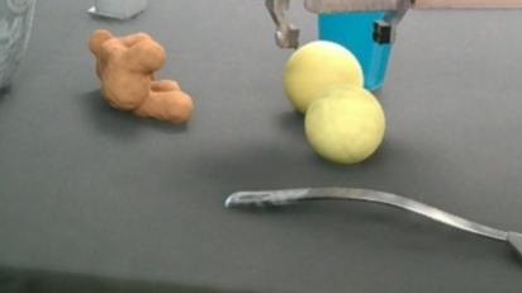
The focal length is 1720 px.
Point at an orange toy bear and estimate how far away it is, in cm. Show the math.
Position in the image: (120, 81)
Opposite edges: (104, 96), (164, 62)
Span in the image = √((164 - 104)² + (96 - 62)²) = 69 px
True span ≈ 5.8 cm
Depth = focal length × true span / span in the image = 1720 × 5.8 / 69 = 144.6 cm
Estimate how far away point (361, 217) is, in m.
1.294
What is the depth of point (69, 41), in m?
1.646
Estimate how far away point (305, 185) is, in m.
1.346
